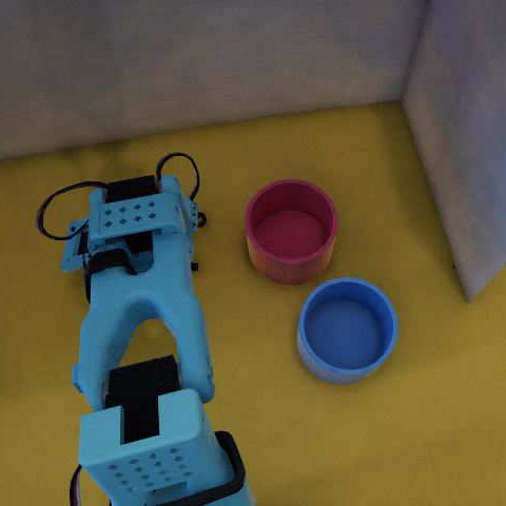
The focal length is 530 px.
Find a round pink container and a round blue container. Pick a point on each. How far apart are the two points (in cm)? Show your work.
Round pink container: pixel (281, 239), depth ~ 51.1 cm
Round blue container: pixel (355, 329), depth ~ 48.4 cm
Difference across the image ~ 10.7 cm
Depth difference = 51.1 - 48.4 = 2.7 cm
Total distance = sqrt(difference across the image**2 + depth difference**2) = sqrt(10.7**2 + 2.7**2) = 11.0 cm
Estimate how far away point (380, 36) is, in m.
0.491
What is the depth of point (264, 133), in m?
0.560
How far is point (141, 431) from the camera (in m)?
0.227
